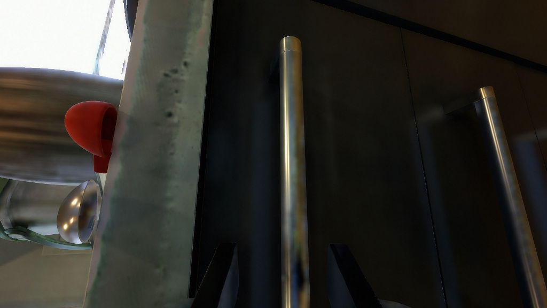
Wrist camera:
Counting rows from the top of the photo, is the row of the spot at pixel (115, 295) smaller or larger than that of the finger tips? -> larger
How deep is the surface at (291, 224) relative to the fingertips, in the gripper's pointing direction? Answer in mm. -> 5 mm
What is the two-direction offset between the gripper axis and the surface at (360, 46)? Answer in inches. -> 2.6 in right, 4.3 in up
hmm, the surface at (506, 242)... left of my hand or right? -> right
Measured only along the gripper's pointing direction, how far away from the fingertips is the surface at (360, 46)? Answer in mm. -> 113 mm
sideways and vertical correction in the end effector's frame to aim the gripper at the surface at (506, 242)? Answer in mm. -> 177 mm right, 42 mm down
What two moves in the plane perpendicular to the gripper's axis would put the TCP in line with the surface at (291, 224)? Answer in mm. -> 4 mm right, 14 mm up
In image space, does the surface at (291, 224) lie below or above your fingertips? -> above
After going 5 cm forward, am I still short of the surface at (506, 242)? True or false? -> true
